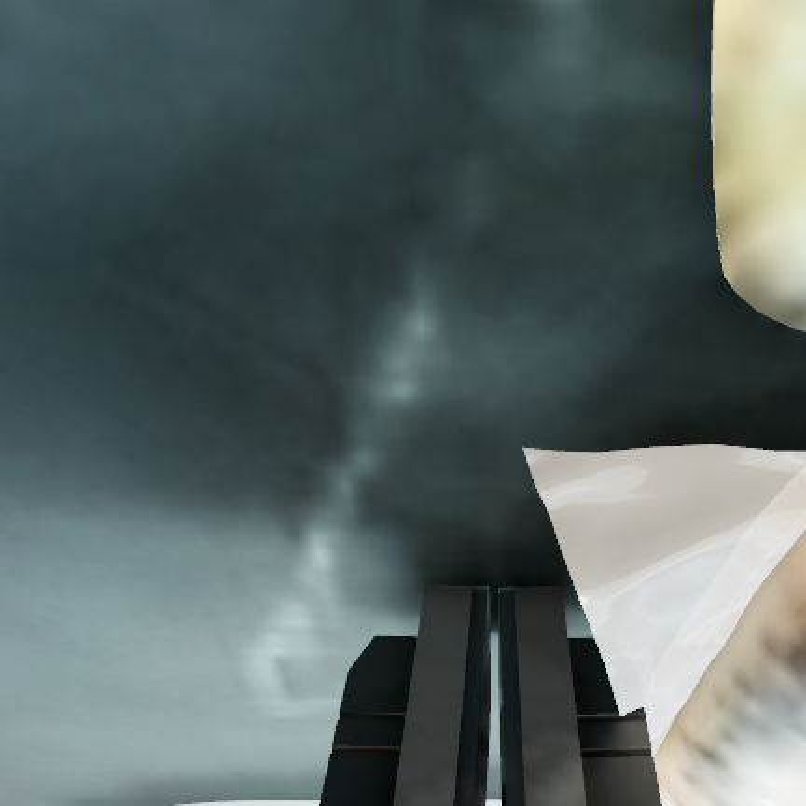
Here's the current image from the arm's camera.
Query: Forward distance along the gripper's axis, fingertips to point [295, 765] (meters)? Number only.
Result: 0.030
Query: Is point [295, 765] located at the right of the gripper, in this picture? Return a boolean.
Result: false
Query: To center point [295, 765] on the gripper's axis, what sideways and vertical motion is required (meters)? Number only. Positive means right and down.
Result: -0.031, 0.047
